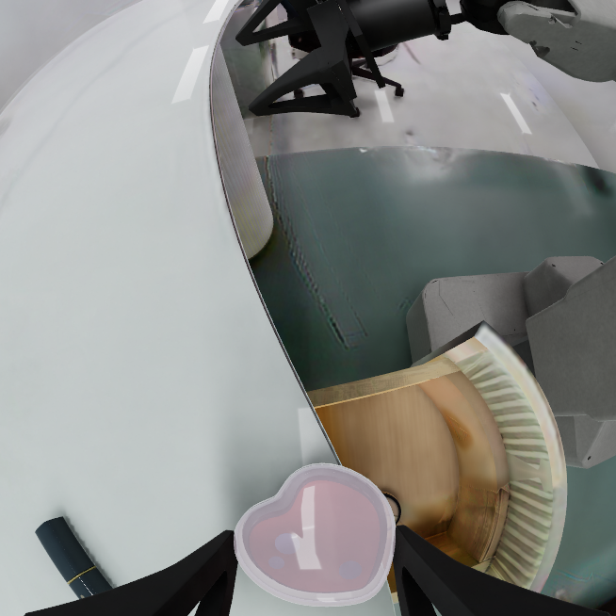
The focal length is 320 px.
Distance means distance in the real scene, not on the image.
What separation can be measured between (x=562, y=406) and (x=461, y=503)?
0.206 metres

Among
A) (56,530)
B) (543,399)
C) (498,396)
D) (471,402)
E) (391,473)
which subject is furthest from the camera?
(391,473)

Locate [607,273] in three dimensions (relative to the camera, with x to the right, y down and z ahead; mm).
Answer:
(337, -43, 249)

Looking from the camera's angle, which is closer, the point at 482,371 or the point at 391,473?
the point at 482,371

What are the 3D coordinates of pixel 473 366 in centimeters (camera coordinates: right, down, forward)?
(14.2, 5.0, 24.7)

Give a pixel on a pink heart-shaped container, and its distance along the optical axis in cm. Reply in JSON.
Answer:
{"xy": [337, 548], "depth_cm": 8.0}

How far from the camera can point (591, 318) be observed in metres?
0.283

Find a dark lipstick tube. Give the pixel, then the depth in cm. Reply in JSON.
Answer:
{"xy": [56, 529], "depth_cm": 11.3}

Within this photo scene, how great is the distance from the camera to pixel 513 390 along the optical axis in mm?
207

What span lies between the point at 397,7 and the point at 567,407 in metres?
0.493

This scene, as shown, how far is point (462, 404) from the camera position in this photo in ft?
0.922

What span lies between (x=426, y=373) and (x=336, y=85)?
245 mm

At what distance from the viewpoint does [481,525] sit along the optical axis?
24.3 centimetres

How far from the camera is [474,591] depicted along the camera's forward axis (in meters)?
0.038

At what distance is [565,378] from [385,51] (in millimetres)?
1672

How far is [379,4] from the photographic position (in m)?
0.147

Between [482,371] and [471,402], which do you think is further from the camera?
[471,402]

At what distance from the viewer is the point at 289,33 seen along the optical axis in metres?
0.222

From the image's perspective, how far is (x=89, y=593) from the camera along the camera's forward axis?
0.097m
